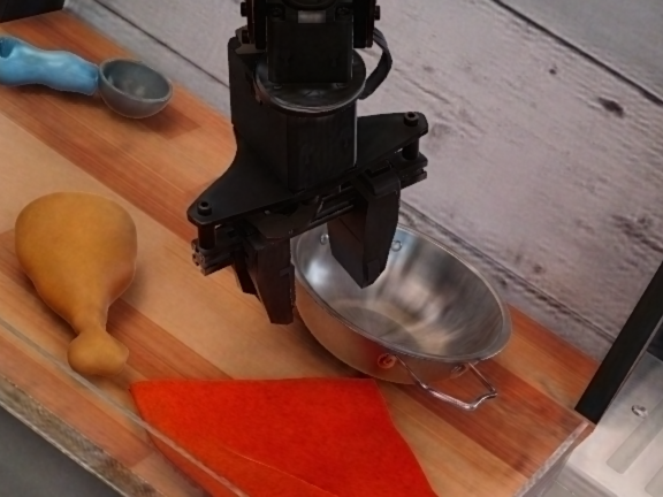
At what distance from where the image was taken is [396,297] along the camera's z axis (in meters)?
0.732

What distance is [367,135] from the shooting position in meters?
0.631

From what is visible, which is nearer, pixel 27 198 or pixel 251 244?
pixel 251 244

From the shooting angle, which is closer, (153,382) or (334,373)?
(153,382)

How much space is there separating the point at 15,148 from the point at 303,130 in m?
0.184

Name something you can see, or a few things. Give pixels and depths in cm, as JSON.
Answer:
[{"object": "chicken leg", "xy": [54, 247], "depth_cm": 63.1}]

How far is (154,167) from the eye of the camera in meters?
0.756

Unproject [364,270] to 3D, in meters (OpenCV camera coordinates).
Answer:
(0.013, 0.009, 0.654)

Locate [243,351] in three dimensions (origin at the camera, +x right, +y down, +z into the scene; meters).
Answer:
(-0.034, 0.040, 0.665)

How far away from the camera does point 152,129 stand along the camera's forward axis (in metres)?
0.783

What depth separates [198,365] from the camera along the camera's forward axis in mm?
646

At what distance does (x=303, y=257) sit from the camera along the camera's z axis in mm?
707

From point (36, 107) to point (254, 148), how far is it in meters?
0.175

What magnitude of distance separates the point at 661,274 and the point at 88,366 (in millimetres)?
237

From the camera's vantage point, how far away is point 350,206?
2.096 feet

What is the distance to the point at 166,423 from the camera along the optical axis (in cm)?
59.7

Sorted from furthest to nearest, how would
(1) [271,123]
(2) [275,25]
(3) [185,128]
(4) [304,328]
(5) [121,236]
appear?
1. (3) [185,128]
2. (4) [304,328]
3. (5) [121,236]
4. (1) [271,123]
5. (2) [275,25]

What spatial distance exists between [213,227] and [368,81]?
0.260ft
